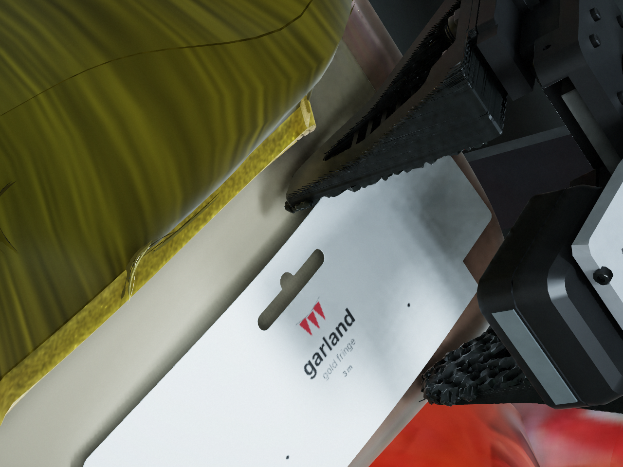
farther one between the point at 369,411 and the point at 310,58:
The point at 369,411
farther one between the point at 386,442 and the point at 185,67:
The point at 386,442
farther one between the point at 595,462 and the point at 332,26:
The point at 595,462
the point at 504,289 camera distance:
47.0 centimetres
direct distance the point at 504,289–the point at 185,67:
9.1 centimetres
